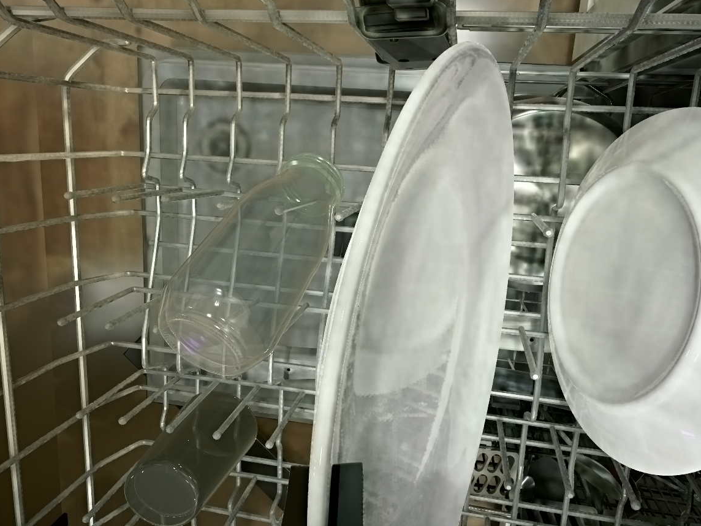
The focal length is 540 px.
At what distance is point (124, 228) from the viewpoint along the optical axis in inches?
44.58

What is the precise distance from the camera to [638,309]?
0.927 feet

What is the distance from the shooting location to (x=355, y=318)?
0.426 ft

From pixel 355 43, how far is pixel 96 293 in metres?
0.756

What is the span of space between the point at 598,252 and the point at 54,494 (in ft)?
4.725

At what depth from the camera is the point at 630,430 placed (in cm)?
28.2

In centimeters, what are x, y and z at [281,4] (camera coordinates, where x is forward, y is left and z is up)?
(97.6, 12.5, 46.9)

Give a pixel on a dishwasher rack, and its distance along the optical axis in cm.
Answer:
[411,20], 25.6 cm

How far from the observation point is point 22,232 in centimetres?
118.0

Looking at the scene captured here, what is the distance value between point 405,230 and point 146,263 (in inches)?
32.87

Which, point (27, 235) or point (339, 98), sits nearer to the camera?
point (339, 98)

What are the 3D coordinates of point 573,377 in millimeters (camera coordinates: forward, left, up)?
(329, -138, -71)

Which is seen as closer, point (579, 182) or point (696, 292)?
point (696, 292)

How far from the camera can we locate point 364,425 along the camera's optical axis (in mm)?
150

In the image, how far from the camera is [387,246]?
0.147 m

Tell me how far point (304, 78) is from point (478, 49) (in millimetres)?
661

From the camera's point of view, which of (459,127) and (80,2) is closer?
(459,127)

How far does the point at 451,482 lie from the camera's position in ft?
0.790

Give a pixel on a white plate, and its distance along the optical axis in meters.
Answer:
(398, 272), 0.158 meters

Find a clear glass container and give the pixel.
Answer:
(207, 319)
